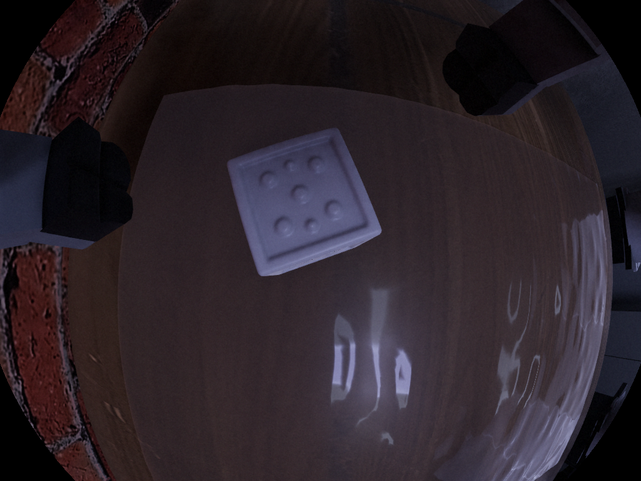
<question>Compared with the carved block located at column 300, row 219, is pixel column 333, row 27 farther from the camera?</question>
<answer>Yes</answer>
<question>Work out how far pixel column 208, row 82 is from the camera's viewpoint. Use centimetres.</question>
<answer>About 15.9 centimetres</answer>
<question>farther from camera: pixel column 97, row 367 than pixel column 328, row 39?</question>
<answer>No</answer>
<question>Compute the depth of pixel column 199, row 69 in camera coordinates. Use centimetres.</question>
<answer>About 16.1 centimetres</answer>
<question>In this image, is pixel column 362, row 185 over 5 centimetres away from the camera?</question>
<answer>Yes</answer>
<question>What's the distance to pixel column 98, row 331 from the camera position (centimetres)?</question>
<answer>About 12.5 centimetres</answer>
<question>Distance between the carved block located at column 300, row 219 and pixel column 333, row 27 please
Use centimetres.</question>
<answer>About 23.1 centimetres</answer>
